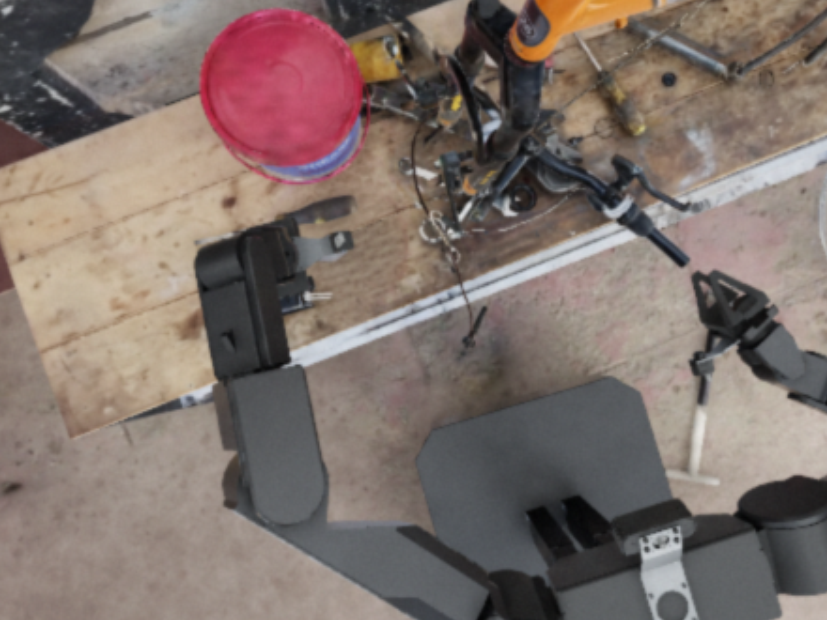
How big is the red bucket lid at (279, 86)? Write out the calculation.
Real size ~ 21.3 cm
Endpoints: (223, 30), (338, 144)
Size in pixels = sqrt((338 - 223)**2 + (144 - 30)**2) = 162 px
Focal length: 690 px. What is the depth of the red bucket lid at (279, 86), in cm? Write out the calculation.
Depth = focal length * real size / size in pixels = 690 * 21.3 / 162 = 90.7 cm
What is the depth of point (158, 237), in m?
1.082
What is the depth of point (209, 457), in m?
1.971
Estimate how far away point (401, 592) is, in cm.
79.1
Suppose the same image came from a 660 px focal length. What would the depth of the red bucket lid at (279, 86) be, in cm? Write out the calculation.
Depth = focal length * real size / size in pixels = 660 * 21.3 / 162 = 86.8 cm
